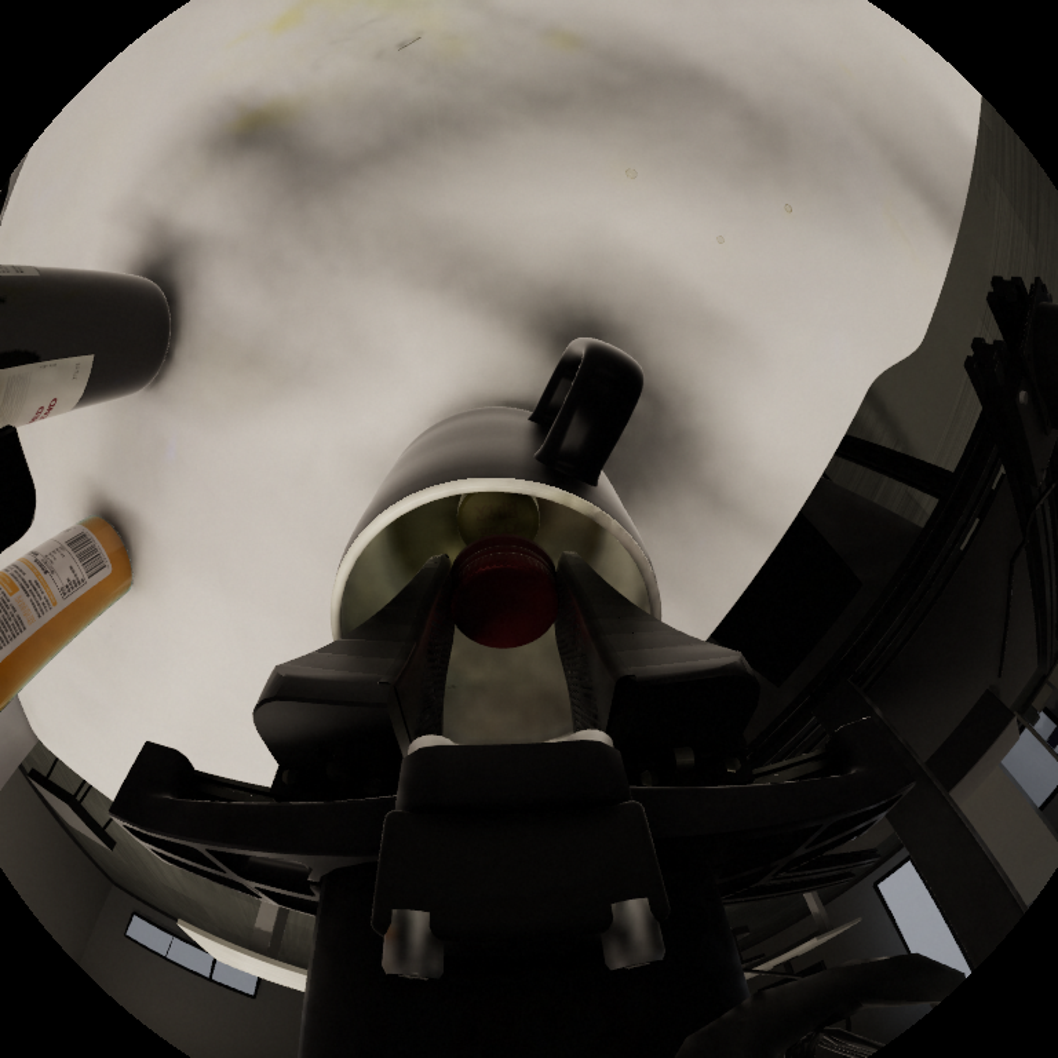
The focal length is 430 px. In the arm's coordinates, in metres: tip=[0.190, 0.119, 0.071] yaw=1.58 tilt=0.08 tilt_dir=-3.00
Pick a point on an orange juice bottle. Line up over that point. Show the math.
Orange juice bottle: pixel (97, 568)
Going straight down, the gripper lands at: (503, 536)
Error right in the picture ~ -0.223 m
Error up in the picture ~ -0.016 m
Picture right, in the arm's axes = (cos(yaw), sin(yaw)) = (cos(1.58), sin(1.58)) = (-0.009, 1.000)
Picture up, in the arm's axes = (-sin(yaw), cos(yaw)) = (-1.000, -0.009)
Move = error right * picture right + error up * picture up = -0.223 * (-0.009, 1.000) + (-0.016) * (-1.000, -0.009) = (0.018, -0.223) m
New position = tip + move = (0.190, 0.119) + (0.018, -0.223) = (0.208, -0.104) m
Distance to move = sqrt(0.018**2 + (-0.223)**2) = 0.224 m
Lined up before the move (within 0.02 m)? 0.224 >= 0.02, so no
